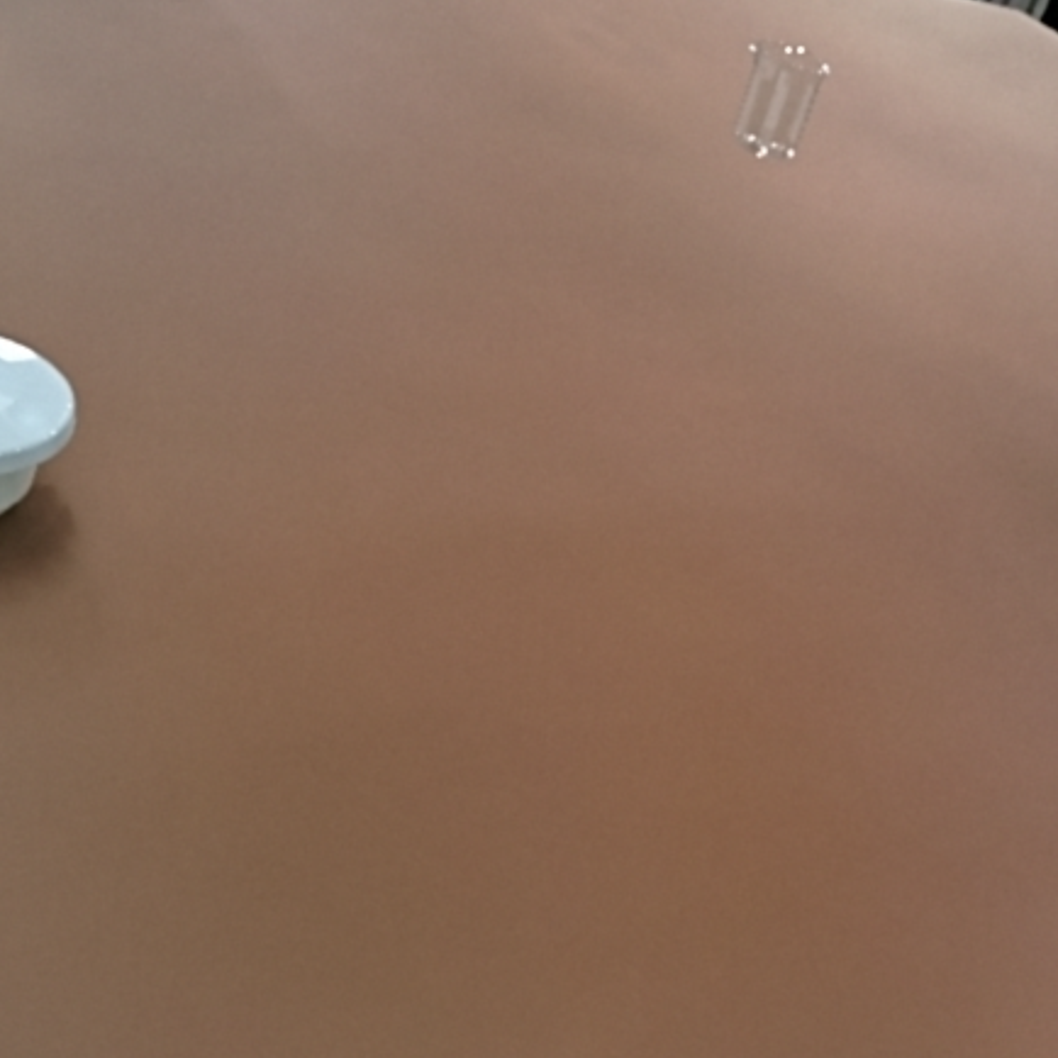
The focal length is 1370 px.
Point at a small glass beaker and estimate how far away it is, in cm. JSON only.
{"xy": [803, 74], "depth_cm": 67.0}
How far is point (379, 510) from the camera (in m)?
0.355
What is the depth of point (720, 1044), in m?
0.257
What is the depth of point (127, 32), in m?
0.557
